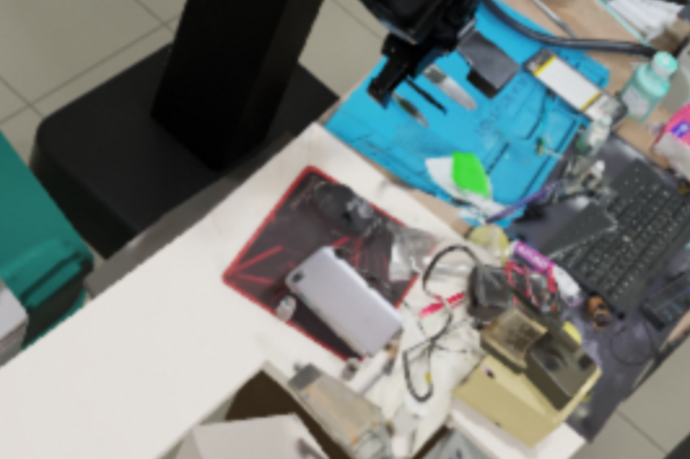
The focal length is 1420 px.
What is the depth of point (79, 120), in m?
2.584
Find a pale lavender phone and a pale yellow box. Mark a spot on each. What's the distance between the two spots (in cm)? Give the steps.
Pale lavender phone: pixel (356, 317), depth: about 177.5 cm
Pale yellow box: pixel (530, 405), depth: about 173.0 cm
Offset across the image: about 23.4 cm
Depth offset = 177.5 - 173.0 = 4.5 cm
Straight-line distance = sqrt(offset across the image^2 + depth offset^2) = sqrt(23.4^2 + 4.5^2) = 23.8 cm
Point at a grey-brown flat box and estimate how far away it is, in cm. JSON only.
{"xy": [369, 444], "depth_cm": 170.8}
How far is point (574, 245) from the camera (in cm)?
201.2
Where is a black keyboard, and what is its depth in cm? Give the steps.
Pixel: (639, 234)
Opposite edges: (588, 205), (664, 269)
Span in the image = sqrt((664 - 588)^2 + (269 - 205)^2) = 99 px
Physical span: about 14.1 cm
Depth = focal length * physical span / span in the image = 1420 * 14.1 / 99 = 202.2 cm
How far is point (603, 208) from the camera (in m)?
2.075
